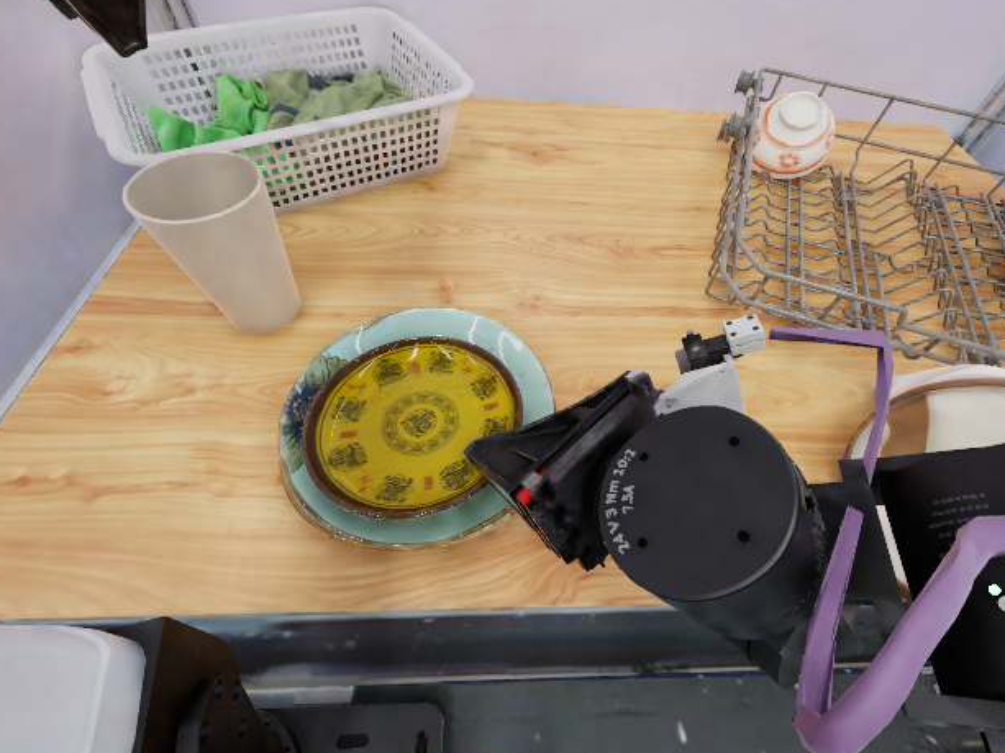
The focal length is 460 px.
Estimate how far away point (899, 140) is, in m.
0.72
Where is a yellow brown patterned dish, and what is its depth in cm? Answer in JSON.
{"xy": [397, 447], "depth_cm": 31.8}
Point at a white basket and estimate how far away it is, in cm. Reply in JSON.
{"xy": [117, 76], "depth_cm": 49.8}
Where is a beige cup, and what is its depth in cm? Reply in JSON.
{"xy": [238, 266], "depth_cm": 34.2}
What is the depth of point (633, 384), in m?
0.24
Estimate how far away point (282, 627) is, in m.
0.29
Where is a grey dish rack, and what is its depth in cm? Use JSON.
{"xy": [738, 127], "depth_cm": 53.0}
